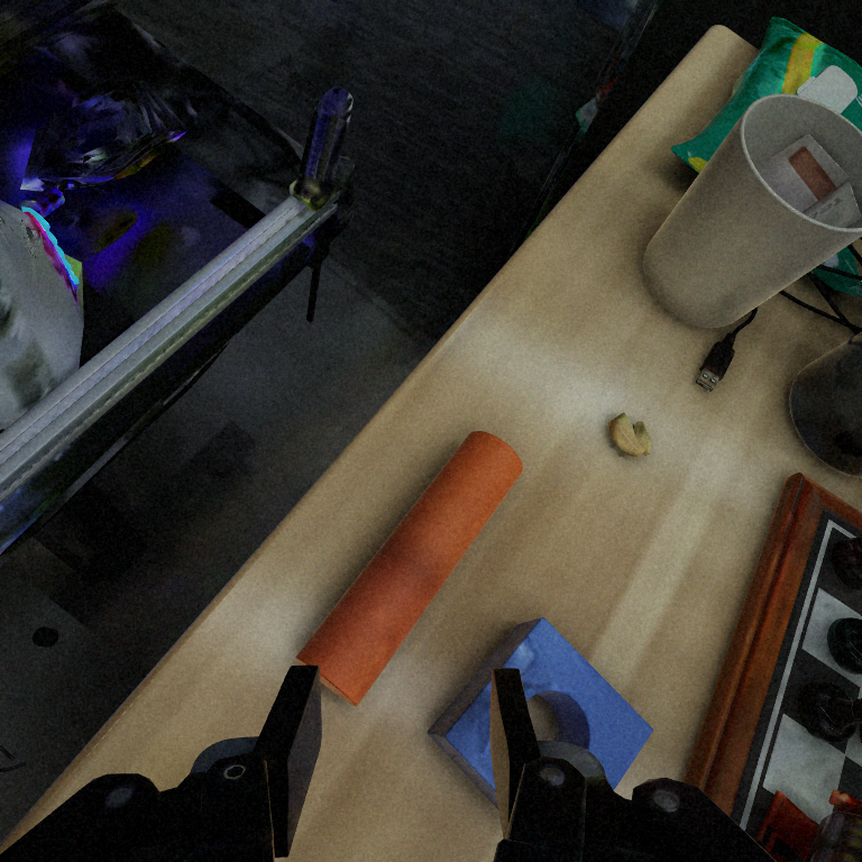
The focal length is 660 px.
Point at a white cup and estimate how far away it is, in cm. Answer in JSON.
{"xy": [803, 176], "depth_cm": 42.4}
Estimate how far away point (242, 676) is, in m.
0.315
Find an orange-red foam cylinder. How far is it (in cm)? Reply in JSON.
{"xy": [462, 492], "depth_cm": 33.8}
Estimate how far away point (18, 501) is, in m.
0.435
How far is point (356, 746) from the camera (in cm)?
31.6
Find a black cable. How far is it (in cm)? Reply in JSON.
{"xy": [716, 366], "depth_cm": 44.5}
